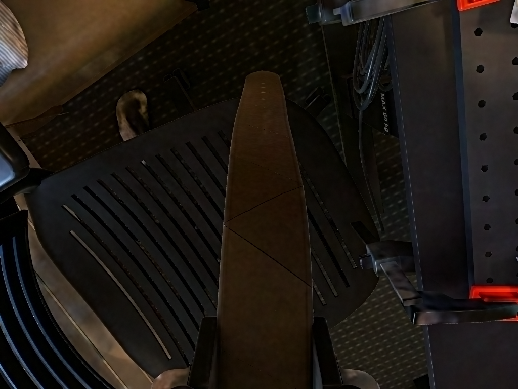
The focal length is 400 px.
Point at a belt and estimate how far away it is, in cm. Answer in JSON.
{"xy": [256, 333], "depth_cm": 15.2}
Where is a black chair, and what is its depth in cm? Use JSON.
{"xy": [197, 208], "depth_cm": 65.5}
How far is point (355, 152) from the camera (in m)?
0.930
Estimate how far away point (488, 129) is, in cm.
30.7
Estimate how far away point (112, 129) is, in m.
1.005
